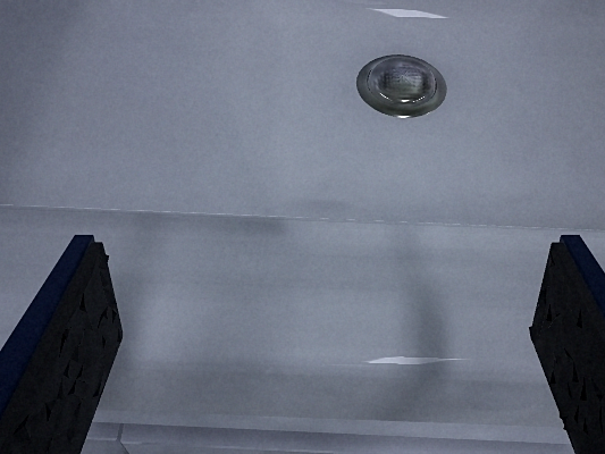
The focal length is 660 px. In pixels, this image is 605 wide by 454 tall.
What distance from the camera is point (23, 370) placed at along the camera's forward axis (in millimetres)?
102

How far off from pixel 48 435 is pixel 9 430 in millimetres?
13

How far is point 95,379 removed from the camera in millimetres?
127

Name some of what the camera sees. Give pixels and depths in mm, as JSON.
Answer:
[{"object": "chrome sink drain stopper", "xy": [400, 78], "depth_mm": 486}]

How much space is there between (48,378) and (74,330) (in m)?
0.012

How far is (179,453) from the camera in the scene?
0.380m

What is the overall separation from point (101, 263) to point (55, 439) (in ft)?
0.115

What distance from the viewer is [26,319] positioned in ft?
0.364

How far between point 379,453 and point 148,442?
0.129 metres

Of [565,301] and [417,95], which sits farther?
[417,95]

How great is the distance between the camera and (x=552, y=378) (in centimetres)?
12.7

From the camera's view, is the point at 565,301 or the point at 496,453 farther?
the point at 496,453

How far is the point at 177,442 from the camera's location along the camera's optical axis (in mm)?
369

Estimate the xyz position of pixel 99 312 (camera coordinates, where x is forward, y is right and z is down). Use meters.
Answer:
(0.129, -0.039, 0.017)

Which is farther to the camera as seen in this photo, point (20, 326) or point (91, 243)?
point (91, 243)

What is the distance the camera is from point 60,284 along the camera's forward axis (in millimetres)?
119

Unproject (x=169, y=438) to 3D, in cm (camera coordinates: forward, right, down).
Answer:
(37.0, -7.4, 11.8)

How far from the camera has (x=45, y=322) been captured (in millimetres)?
110
